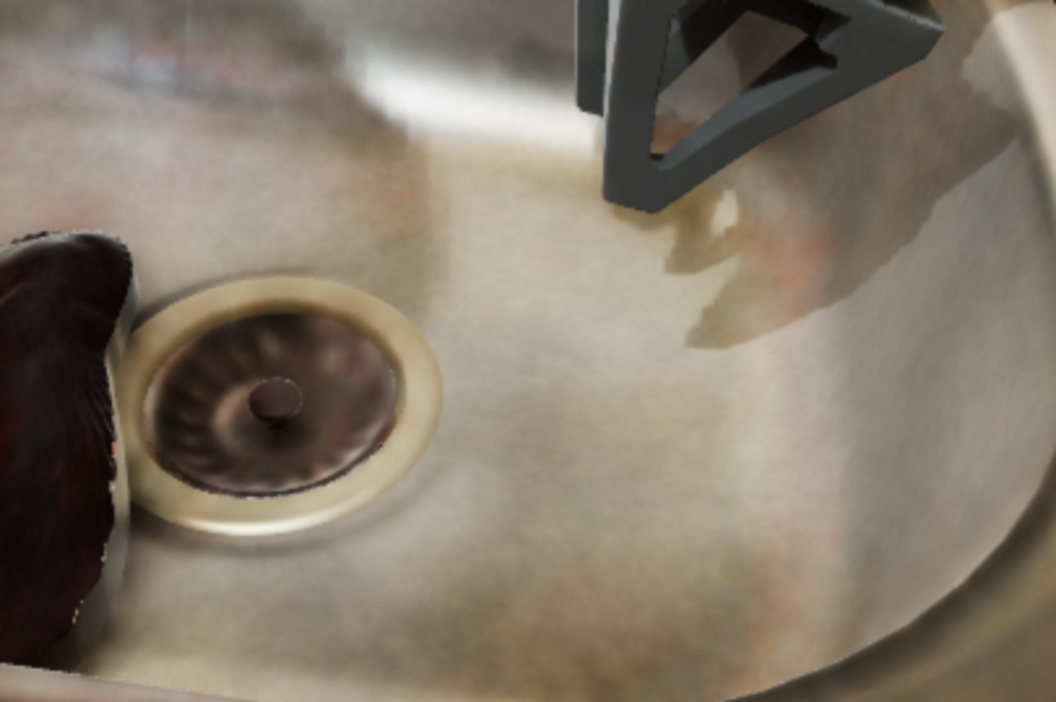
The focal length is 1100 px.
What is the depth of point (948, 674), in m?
0.154
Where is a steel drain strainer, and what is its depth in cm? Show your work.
Position in the image: (258, 412)
Edges: (145, 405), (397, 405)
Size in pixels = 397 - 145 = 252 px
Real size ≈ 7.5 cm
Depth = focal length * real size / size in pixels = 1100 * 7.5 / 252 = 32.7 cm
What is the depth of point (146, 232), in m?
0.381
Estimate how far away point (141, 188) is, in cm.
39.4
